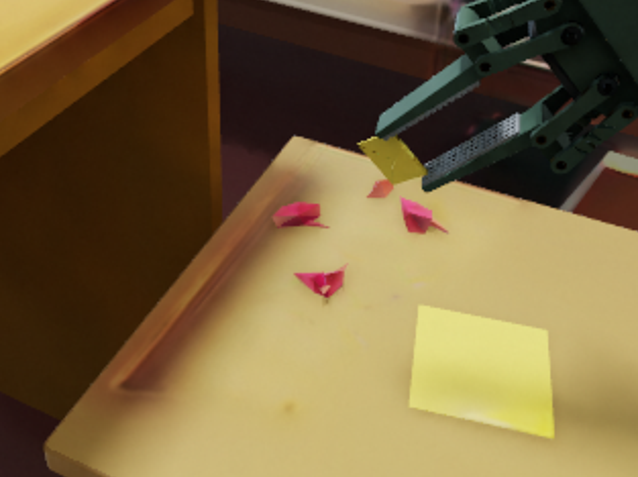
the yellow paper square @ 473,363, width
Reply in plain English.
Close to 0.10 m.
